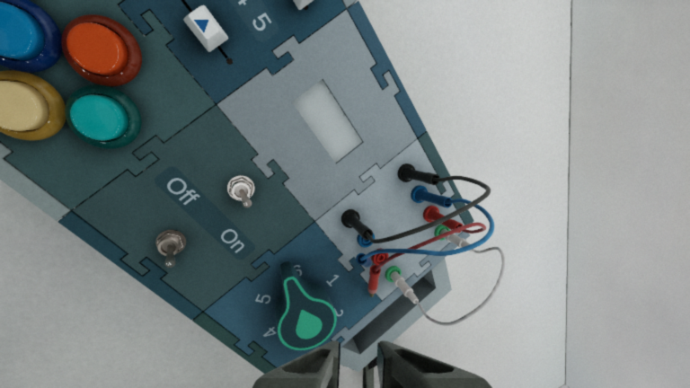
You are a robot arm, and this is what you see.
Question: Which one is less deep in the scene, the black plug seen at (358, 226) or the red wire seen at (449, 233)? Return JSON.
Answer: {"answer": "red wire"}

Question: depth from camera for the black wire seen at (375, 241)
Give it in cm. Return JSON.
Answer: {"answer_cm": 17.1}

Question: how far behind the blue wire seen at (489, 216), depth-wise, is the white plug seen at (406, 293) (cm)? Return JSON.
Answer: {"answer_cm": 6.3}

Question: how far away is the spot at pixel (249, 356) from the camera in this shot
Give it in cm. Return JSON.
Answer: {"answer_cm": 22.7}

